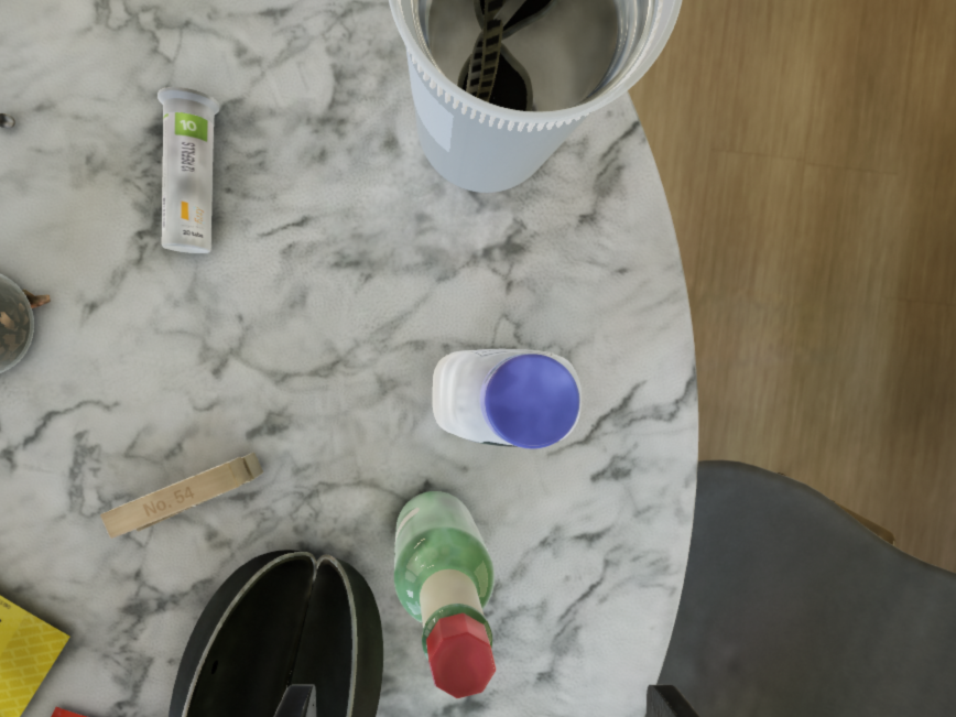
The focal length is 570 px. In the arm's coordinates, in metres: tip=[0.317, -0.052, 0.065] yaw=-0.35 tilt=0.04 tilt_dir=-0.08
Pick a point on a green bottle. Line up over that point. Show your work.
Green bottle: at (452, 582)
Where the gripper would land: (464, 639)
Error right in the image ≈ -0.001 m
Error up in the image ≈ 0.003 m
Image right, in the arm's axes = (cos(yaw), sin(yaw)) = (cos(-0.35), sin(-0.35)) = (0.939, -0.343)
Image up, in the arm's axes = (-sin(yaw), cos(yaw)) = (0.343, 0.939)
Move = error right × image right + error up × image up = -0.001 × (0.939, -0.343) + 0.003 × (0.343, 0.939) = (0.000, 0.003) m
New position = tip + move = (0.317, -0.052) + (0.000, 0.003) = (0.317, -0.049) m
Length of the move = √(0.000² + 0.003²) = 0.003 m
Lined up before the move (within 0.02 m)? 0.003 < 0.02, so yes
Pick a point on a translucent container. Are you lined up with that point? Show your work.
Translucent container: at (504, 142)
Where the gripper would land: (464, 639)
Error right in the image ≈ 0.027 m
Error up in the image ≈ 0.195 m
Image right, in the arm's axes = (cos(yaw), sin(yaw)) = (cos(-0.35), sin(-0.35)) = (0.939, -0.343)
Image up, in the arm's axes = (-sin(yaw), cos(yaw)) = (0.343, 0.939)
Move = error right × image right + error up × image up = 0.027 × (0.939, -0.343) + 0.195 × (0.343, 0.939) = (0.092, 0.174) m
New position = tip + move = (0.317, -0.052) + (0.092, 0.174) = (0.409, 0.122) m
Length of the move = √(0.092² + 0.174²) = 0.197 m
Lined up (within 0.02 m)? 0.197 ≥ 0.02, so no
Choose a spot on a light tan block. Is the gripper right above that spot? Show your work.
Light tan block: at (174, 492)
Where the gripper would land: (464, 639)
Error right in the image ≈ -0.145 m
Error up in the image ≈ 0.025 m
Image right, in the arm's axes = (cos(yaw), sin(yaw)) = (cos(-0.35), sin(-0.35)) = (0.939, -0.343)
Image up, in the arm's axes = (-sin(yaw), cos(yaw)) = (0.343, 0.939)
Move = error right × image right + error up × image up = -0.145 × (0.939, -0.343) + 0.025 × (0.343, 0.939) = (-0.128, 0.073) m
New position = tip + move = (0.317, -0.052) + (-0.128, 0.073) = (0.189, 0.021) m
Length of the move = √((-0.128)² + 0.073²) = 0.147 m
Lined up (within 0.02 m)? 0.147 ≥ 0.02, so no
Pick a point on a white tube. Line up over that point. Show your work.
White tube: at (178, 102)
Where the gripper would land: (464, 639)
Error right in the image ≈ -0.146 m
Error up in the image ≈ 0.242 m
Image right, in the arm's axes = (cos(yaw), sin(yaw)) = (cos(-0.35), sin(-0.35)) = (0.939, -0.343)
Image up, in the arm's axes = (-sin(yaw), cos(yaw)) = (0.343, 0.939)
Move = error right × image right + error up × image up = -0.146 × (0.939, -0.343) + 0.242 × (0.343, 0.939) = (-0.054, 0.277) m
New position = tip + move = (0.317, -0.052) + (-0.054, 0.277) = (0.263, 0.225) m
Length of the move = √((-0.054)² + 0.277²) = 0.282 m
Lined up before the move (within 0.02 m)? 0.282 ≥ 0.02, so no
